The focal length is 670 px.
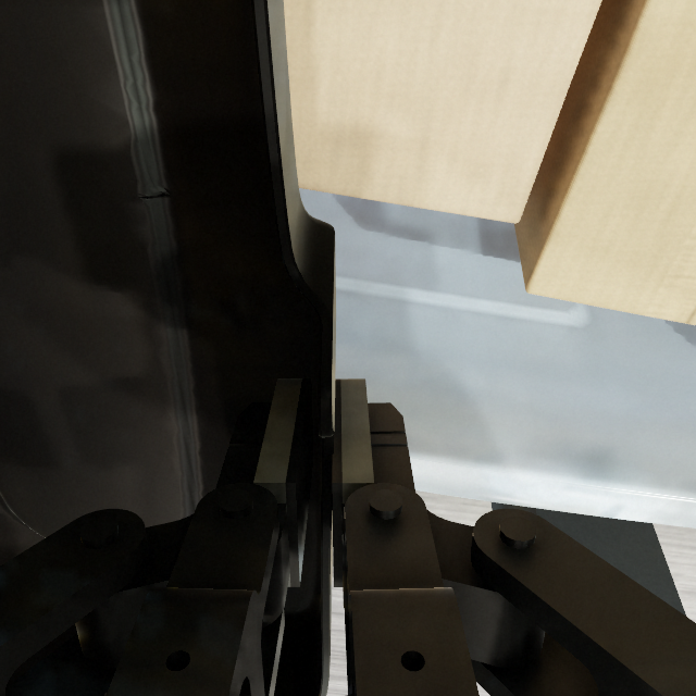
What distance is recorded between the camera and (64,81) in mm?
121

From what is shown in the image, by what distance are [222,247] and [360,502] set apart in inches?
2.61

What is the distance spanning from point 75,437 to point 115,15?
0.108 metres

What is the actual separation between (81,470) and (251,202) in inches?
3.90

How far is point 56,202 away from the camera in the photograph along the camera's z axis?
13.6 cm

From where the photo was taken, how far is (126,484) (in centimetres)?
18.9

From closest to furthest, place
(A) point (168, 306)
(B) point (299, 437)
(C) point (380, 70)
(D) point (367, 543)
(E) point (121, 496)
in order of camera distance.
(D) point (367, 543) < (B) point (299, 437) < (A) point (168, 306) < (E) point (121, 496) < (C) point (380, 70)

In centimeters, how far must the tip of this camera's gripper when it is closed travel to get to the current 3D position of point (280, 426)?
1.9

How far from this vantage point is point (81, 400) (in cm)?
17.0

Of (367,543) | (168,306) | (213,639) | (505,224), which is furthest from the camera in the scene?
(505,224)

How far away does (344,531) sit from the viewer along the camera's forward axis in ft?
0.333

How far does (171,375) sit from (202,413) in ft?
0.051

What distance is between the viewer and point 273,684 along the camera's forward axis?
9.7 centimetres

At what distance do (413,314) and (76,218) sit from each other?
0.294 meters

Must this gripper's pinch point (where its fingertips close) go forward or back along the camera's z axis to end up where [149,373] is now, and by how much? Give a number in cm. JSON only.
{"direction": "forward", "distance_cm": 2.7}

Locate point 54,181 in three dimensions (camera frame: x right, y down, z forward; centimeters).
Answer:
(-5.8, -3.3, 13.3)

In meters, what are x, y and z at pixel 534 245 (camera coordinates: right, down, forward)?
(0.094, -0.052, 0.341)

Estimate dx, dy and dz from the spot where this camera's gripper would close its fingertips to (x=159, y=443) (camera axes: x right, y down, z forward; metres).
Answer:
(-0.045, 0.007, 0.042)

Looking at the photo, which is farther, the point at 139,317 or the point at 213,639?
the point at 139,317

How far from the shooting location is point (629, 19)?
0.891 feet

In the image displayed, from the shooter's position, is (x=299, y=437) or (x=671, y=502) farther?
(x=671, y=502)

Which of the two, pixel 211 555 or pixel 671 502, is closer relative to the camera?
pixel 211 555

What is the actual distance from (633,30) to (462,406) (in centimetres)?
19.3

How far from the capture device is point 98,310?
15.2cm

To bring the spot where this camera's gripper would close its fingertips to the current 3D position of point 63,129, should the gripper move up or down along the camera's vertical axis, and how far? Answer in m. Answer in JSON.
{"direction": "up", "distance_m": 0.059}

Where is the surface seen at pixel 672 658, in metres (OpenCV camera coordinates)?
(0.036, 0.035, 0.076)

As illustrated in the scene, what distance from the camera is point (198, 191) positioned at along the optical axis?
0.439 feet
